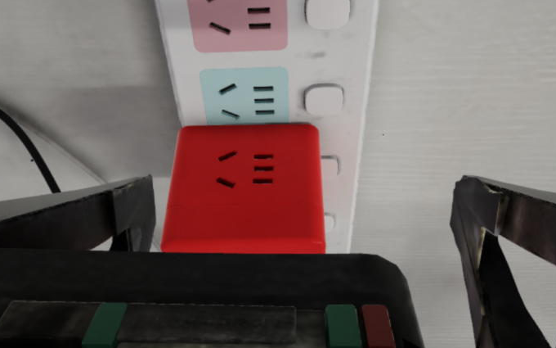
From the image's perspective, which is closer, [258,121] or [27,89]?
[258,121]

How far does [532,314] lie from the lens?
1.461 ft

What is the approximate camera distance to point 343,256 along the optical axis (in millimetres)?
69

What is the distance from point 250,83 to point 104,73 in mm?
73

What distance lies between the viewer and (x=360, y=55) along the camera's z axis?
8.68 inches

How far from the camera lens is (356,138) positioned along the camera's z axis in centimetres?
25.4

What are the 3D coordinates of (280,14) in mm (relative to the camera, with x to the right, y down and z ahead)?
(1, -56, 206)

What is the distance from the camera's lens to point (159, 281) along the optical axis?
65 millimetres

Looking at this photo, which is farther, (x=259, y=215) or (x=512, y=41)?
(x=512, y=41)

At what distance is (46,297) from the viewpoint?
0.204 feet

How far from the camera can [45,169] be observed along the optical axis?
0.26 m

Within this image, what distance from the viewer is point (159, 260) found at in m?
0.07

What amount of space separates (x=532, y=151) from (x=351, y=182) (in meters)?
0.10

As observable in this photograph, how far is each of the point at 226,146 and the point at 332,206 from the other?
0.08 meters

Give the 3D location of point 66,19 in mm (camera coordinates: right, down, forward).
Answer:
(-85, -62, 239)

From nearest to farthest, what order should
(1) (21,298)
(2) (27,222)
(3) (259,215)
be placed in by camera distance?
1. (1) (21,298)
2. (2) (27,222)
3. (3) (259,215)

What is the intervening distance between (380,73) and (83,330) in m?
0.23

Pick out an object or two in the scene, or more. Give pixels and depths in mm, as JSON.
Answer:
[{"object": "white charging cable", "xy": [82, 167], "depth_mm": 300}, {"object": "black usb cable", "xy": [32, 146], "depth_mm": 262}]
